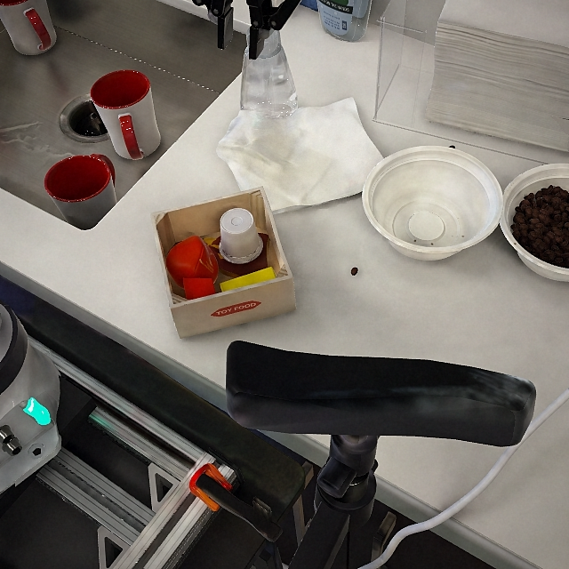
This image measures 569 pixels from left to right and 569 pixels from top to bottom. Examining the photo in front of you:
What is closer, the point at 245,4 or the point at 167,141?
the point at 245,4

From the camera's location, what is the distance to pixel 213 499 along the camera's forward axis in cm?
78.0

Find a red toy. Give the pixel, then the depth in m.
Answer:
(204, 262), 0.894 m

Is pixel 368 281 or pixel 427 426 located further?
pixel 368 281

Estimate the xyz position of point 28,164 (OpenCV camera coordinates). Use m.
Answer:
(-0.402, -0.189, 1.299)

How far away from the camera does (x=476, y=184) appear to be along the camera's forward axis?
950mm

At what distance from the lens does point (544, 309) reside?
0.892 meters

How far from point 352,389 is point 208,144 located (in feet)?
2.221

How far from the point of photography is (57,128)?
1.345m

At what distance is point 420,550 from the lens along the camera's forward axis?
91.8 cm

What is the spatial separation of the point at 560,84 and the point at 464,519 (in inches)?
19.57

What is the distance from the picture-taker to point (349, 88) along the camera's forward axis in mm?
1103

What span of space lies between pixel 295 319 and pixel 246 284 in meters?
0.066

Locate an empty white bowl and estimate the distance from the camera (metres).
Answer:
(427,215), 0.968 metres

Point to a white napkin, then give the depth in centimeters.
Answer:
(315, 166), 100.9 centimeters

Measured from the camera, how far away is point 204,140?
106.4 centimetres

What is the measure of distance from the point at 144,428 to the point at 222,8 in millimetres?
420

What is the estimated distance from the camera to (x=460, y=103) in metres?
1.016

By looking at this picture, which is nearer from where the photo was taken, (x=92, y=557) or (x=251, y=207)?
(x=92, y=557)

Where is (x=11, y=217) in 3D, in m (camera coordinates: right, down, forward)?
(-0.333, -0.082, 1.008)
